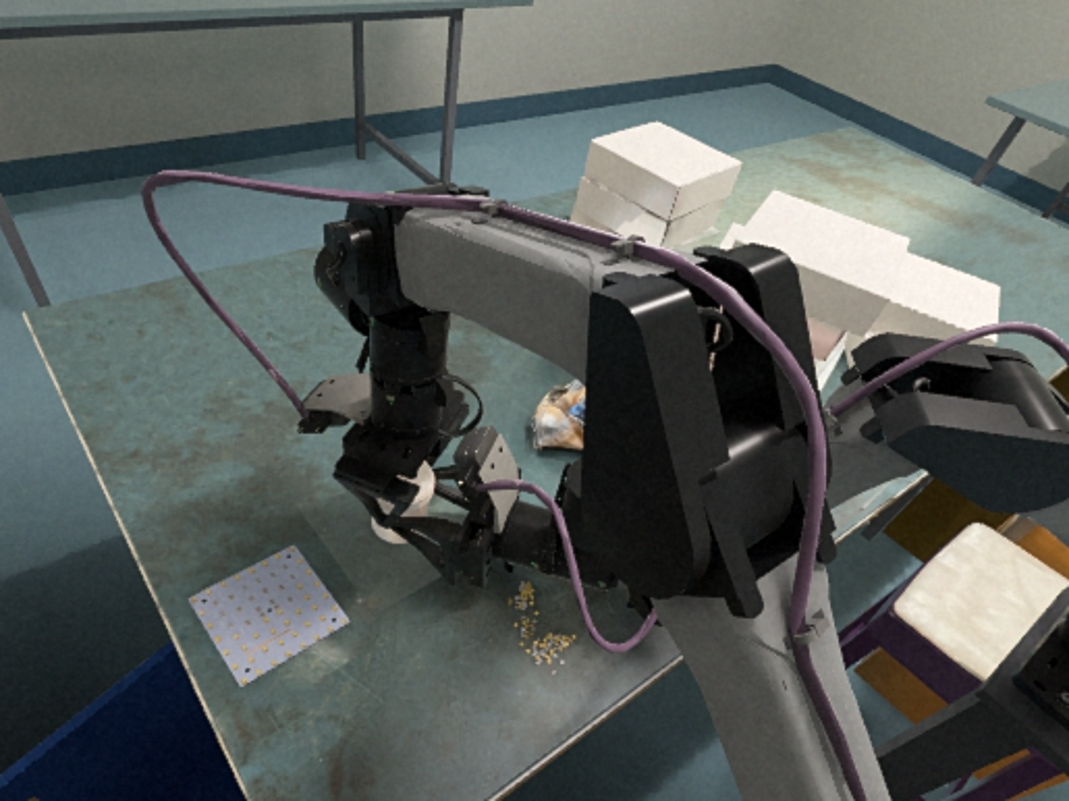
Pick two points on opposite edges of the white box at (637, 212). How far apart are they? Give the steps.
Physical size ≈ 22.5 cm
Edges: (575, 203), (713, 225)
Size in the image = √((713 − 575)² + (225 − 203)²) = 140 px
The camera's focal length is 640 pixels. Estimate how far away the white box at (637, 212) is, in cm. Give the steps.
Depth = focal length × physical size / size in the image = 640 × 22.5 / 140 = 102.9 cm
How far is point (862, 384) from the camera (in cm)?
42.2
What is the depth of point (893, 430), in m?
0.38
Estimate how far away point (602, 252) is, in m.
0.28
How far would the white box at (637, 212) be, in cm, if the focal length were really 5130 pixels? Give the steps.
Depth = focal length × physical size / size in the image = 5130 × 22.5 / 140 = 824.5 cm
